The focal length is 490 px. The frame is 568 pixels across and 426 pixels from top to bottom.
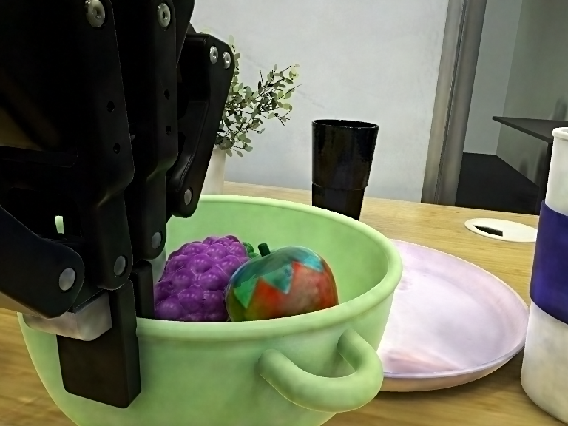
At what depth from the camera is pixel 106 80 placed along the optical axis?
9.8 cm

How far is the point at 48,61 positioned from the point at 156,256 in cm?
6.0

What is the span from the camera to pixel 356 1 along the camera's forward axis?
75.2 centimetres

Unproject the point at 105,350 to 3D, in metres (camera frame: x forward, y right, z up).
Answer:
(0.130, -0.047, -0.036)

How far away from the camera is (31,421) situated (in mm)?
255

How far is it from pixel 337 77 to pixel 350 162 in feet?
1.03

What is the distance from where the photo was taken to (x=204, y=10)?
2.621ft

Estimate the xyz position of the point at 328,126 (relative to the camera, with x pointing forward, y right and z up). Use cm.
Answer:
(50.8, 4.6, 9.0)

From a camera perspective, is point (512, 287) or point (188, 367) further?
point (512, 287)

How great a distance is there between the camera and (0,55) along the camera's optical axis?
82mm

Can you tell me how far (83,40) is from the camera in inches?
3.58

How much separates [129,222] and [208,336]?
38 mm

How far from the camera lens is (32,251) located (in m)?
0.09

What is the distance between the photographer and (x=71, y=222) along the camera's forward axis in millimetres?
134

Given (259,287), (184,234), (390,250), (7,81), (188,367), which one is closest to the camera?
(7,81)

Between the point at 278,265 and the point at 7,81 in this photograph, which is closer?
the point at 7,81

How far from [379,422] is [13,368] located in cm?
21.9
